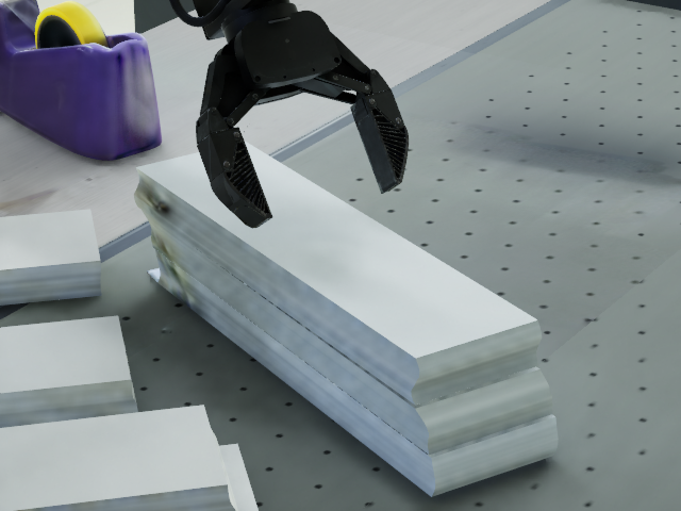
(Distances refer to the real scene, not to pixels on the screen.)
point (x=314, y=119) to point (x=344, y=443) straight line ... 2.0 feet
farther item, point (x=262, y=243) vs point (x=535, y=11) ... point (x=535, y=11)
point (x=538, y=470) depth value ... 4.7 feet
depth of point (x=7, y=236) ... 5.5 feet
point (x=344, y=443) camera range ... 4.8 feet
Euclidean distance point (x=538, y=470) to point (x=535, y=11) ... 3.2 feet
est. distance point (x=262, y=243) to point (x=7, y=236) ... 0.9 feet
camera range to point (x=44, y=22) ... 6.4 feet
